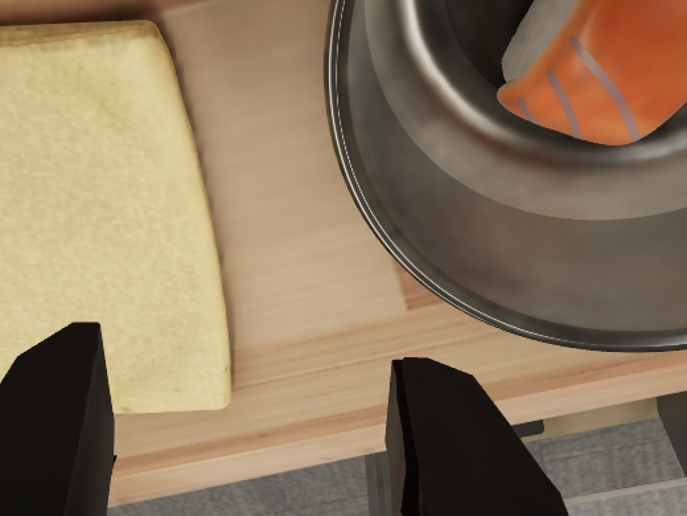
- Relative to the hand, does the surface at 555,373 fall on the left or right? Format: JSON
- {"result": "right"}
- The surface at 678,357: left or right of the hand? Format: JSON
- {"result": "right"}
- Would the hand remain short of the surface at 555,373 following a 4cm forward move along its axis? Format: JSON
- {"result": true}
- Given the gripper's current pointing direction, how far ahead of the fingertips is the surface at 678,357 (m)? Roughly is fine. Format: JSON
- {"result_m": 0.07}
